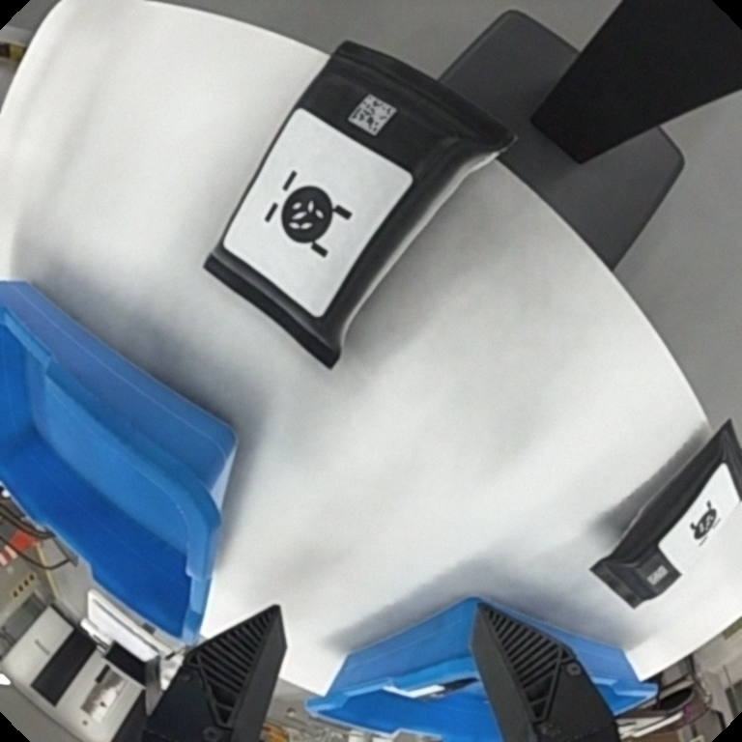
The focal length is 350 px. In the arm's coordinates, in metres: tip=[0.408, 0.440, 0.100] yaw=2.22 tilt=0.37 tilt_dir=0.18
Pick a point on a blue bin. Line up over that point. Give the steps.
Blue bin: at (152, 543)
Where the gripper would land: (398, 502)
Error right in the picture ≈ -0.233 m
Error up in the picture ≈ -0.105 m
Picture right, in the arm's axes = (cos(yaw), sin(yaw)) = (cos(2.22), sin(2.22)) = (-0.605, 0.797)
Picture up, in the arm's axes = (-sin(yaw), cos(yaw)) = (-0.797, -0.605)
Move = error right × picture right + error up × picture up = -0.233 × (-0.605, 0.797) + (-0.105) × (-0.797, -0.605) = (0.225, -0.122) m
Goal = tip + move = (0.408, 0.440) + (0.225, -0.122) = (0.633, 0.318) m
Length of the move = √(0.225² + (-0.122)²) = 0.256 m
Already lined up (within 0.02 m)? 0.256 ≥ 0.02, so no
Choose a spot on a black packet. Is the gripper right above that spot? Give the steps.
Black packet: at (678, 544)
Where the gripper would land: (398, 502)
Error right in the picture ≈ 0.179 m
Error up in the picture ≈ -0.003 m
Picture right, in the arm's axes = (cos(yaw), sin(yaw)) = (cos(2.22), sin(2.22)) = (-0.605, 0.797)
Picture up, in the arm's axes = (-sin(yaw), cos(yaw)) = (-0.797, -0.605)
Move = error right × picture right + error up × picture up = 0.179 × (-0.605, 0.797) + (-0.003) × (-0.797, -0.605) = (-0.106, 0.144) m
Goal = tip + move = (0.408, 0.440) + (-0.106, 0.144) = (0.302, 0.584) m
Length of the move = √((-0.106)² + 0.144²) = 0.179 m
Lined up (within 0.02 m)? 0.179 ≥ 0.02, so no
